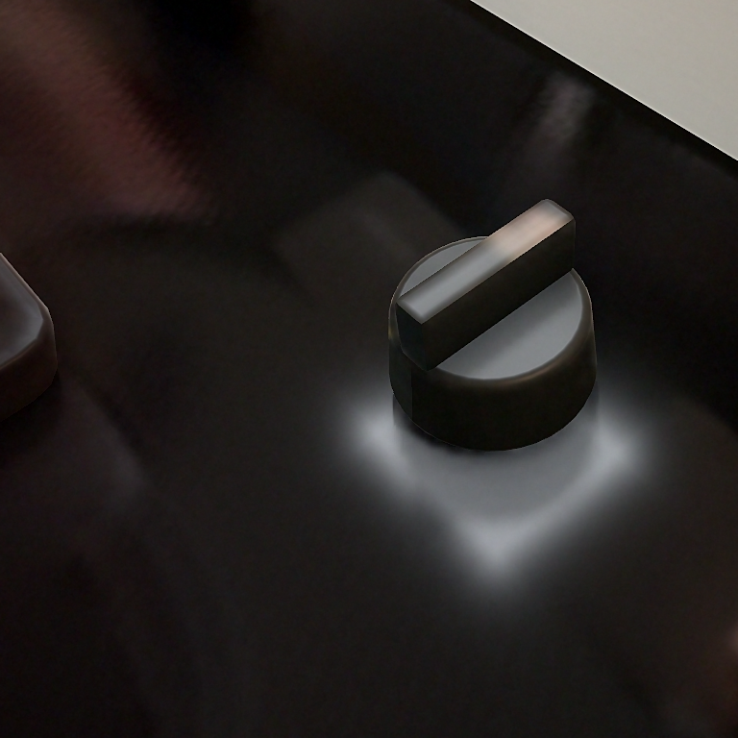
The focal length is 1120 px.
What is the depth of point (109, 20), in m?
0.34
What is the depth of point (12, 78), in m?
0.33
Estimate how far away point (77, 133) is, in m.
0.31
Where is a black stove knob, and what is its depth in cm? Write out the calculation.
Position in the image: (524, 322)
Edge pixels: (470, 238), (511, 449)
Span in pixels = √((511 − 470)² + (449 − 238)²) = 215 px
Actual span ≈ 4.5 cm
Distance from the camera = focal length × actual span ÷ span in pixels = 1120 × 4.5 ÷ 215 = 23.4 cm
